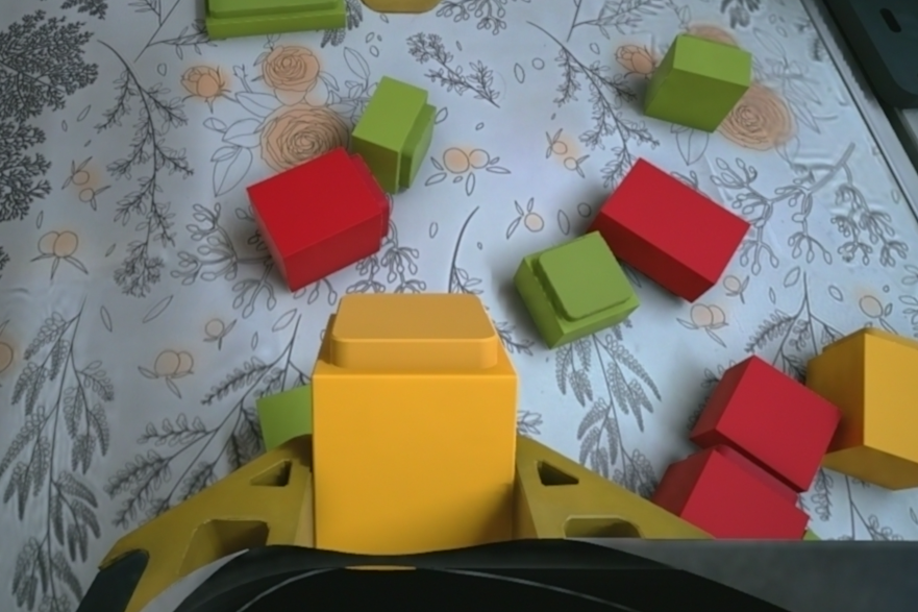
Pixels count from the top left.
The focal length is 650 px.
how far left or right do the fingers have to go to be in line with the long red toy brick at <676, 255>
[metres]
right by 0.099 m

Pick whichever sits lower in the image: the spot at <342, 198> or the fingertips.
the fingertips

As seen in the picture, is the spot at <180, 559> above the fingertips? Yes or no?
no

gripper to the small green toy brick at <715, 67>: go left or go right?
right

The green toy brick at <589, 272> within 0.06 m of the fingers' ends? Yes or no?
no

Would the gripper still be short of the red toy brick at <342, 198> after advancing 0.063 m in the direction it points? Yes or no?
yes

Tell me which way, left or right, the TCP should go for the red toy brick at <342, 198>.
left

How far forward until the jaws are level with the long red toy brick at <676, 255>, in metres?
approximately 0.110 m

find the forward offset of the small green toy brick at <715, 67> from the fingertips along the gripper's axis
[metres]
approximately 0.184 m

